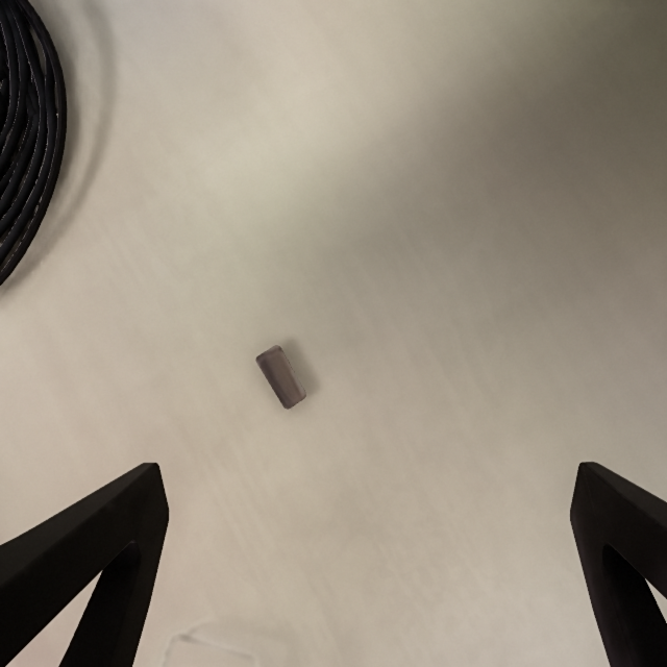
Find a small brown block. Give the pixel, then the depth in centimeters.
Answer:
[294, 392], 18.6 centimeters

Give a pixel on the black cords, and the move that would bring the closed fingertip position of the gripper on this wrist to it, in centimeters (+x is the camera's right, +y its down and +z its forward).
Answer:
(63, 100), offset (-10.0, -11.1, 8.8)

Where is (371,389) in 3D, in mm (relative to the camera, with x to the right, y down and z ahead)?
(12, 18, 187)

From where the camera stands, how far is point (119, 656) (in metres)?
0.09

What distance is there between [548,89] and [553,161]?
2.6 centimetres

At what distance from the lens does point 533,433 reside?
18.2cm

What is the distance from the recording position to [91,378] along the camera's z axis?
0.19 meters

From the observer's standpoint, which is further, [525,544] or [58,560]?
[525,544]

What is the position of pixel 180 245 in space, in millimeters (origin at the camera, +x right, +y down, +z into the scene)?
(-53, -30, 199)

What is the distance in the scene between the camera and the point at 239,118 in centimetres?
20.4

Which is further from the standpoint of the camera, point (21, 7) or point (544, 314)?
point (21, 7)

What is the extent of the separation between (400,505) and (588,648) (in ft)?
0.23

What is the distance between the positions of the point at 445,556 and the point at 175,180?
154mm

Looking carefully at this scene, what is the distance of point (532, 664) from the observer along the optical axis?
0.566 ft

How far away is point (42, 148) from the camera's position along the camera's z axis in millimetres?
203

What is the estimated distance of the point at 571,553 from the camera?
0.18 m

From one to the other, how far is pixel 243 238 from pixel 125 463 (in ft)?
0.28

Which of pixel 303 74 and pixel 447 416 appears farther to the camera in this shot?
pixel 303 74

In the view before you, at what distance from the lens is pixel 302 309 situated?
0.19m
